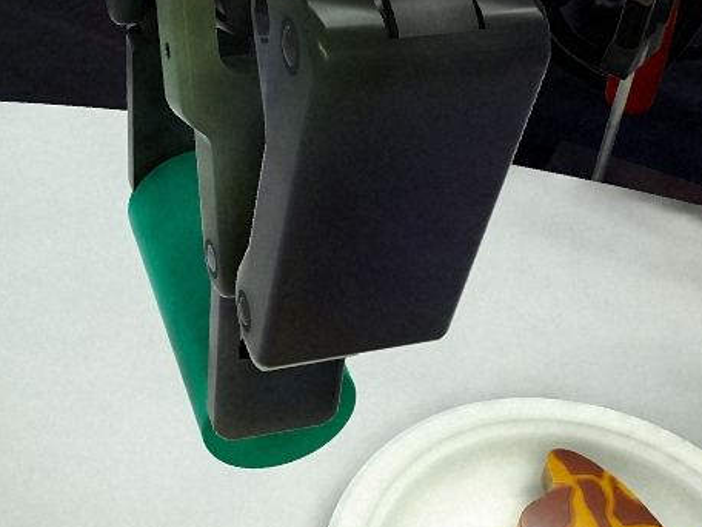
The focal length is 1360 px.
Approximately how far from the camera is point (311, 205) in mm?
153

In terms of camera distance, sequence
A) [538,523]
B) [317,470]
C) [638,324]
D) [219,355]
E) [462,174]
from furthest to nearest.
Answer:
[638,324] → [317,470] → [538,523] → [219,355] → [462,174]

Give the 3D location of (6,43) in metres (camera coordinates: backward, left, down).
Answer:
(-1.909, 0.475, -0.302)

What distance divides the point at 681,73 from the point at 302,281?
6.344 feet

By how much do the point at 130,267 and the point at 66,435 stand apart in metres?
0.08

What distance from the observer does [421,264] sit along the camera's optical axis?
0.17 metres

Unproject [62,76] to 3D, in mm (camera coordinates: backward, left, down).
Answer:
(-1866, 390, -252)

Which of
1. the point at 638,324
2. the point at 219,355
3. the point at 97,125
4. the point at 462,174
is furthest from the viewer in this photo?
the point at 97,125

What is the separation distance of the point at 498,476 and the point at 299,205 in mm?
309

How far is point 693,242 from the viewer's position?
0.55m

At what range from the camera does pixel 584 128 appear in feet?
6.20

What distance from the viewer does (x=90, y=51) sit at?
191.4 centimetres

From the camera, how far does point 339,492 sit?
443 millimetres

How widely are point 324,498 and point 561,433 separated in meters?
0.08

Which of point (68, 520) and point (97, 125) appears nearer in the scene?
point (68, 520)

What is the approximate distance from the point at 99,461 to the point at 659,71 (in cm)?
34.3

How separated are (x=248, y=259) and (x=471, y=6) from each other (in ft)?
0.16

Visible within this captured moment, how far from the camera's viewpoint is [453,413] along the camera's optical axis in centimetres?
44.8

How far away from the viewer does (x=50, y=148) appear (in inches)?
22.05

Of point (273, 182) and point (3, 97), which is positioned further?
point (3, 97)

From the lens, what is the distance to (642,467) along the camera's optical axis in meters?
0.45

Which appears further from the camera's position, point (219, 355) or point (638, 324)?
point (638, 324)

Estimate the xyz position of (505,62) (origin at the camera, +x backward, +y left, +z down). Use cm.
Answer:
(-14.5, -1.6, -2.1)
